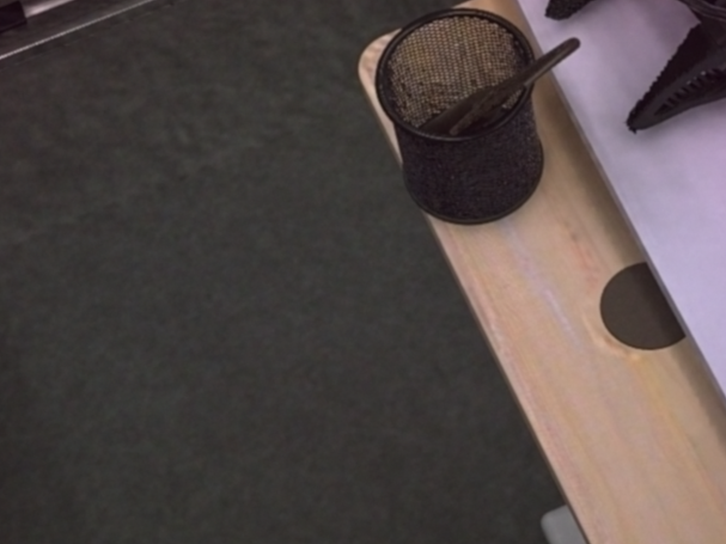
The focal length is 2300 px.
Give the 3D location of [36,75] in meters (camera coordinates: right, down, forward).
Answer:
(-0.315, -0.189, 2.219)

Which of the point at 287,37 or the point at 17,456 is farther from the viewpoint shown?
the point at 287,37

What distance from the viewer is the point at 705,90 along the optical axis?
1.315 m

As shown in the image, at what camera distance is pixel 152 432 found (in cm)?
200.6

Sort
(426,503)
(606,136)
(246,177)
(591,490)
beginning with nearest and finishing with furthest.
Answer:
(591,490)
(606,136)
(426,503)
(246,177)

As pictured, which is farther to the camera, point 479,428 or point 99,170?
point 99,170

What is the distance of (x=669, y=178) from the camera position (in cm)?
131.7

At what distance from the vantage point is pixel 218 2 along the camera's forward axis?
222.9 cm

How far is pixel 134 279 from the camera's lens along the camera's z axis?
6.847 ft

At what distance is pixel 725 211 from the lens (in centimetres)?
130.1

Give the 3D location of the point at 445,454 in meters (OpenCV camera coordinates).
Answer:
(0.070, 0.155, 1.952)

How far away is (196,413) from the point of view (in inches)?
79.08

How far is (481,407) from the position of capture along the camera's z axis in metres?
1.970

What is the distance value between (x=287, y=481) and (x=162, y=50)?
48.1cm

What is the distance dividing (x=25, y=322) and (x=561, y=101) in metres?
0.832

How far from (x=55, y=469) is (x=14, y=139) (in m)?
0.355

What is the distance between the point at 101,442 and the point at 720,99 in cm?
83.8
